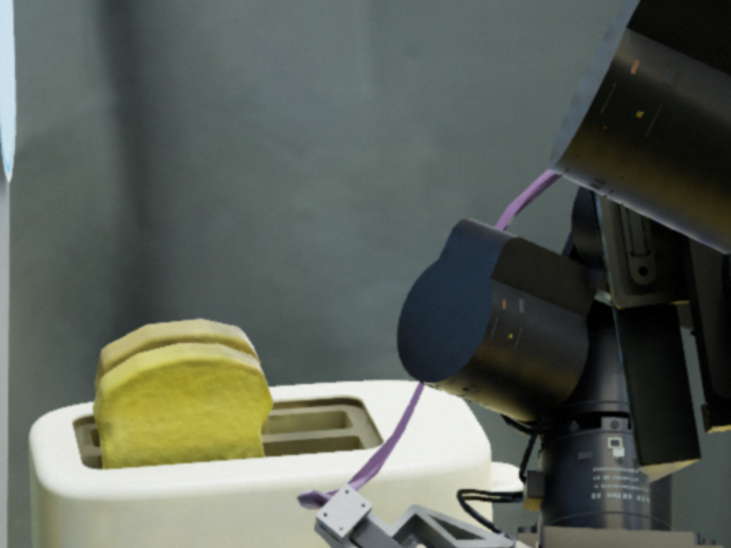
Input: distance camera point <711, 327>
Give it in feet. Digits only.
Output: 3.0
Input: Now determine: point <234, 405> or point <595, 407>, which is farther from the camera?
Output: point <234, 405>
Input: How far away from the viewer does point <554, 525> sit? Give it in feet. Digits only.
Output: 4.0
Input: If I'm looking through this camera, how far away is point <489, 279>? Give it in feet. Digits only.
Output: 3.9
